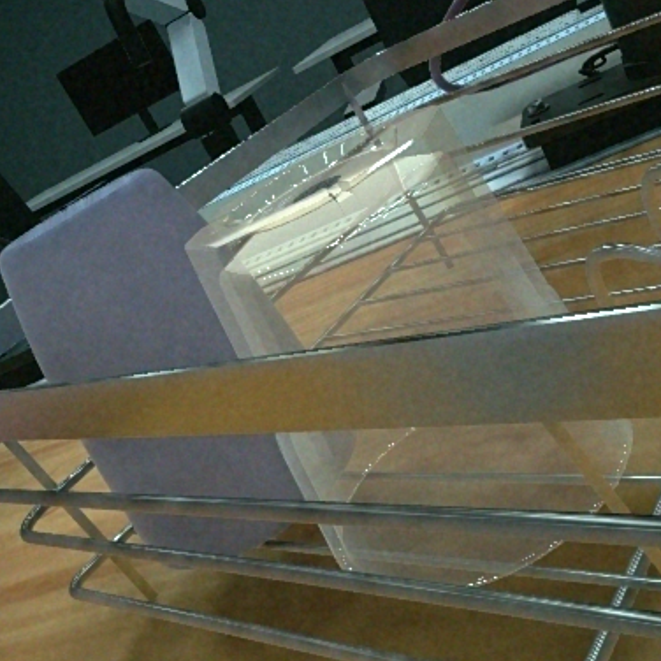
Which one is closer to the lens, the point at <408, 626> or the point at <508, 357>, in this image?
The point at <508, 357>
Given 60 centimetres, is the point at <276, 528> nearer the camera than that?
Yes
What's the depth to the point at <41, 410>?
18.1 centimetres
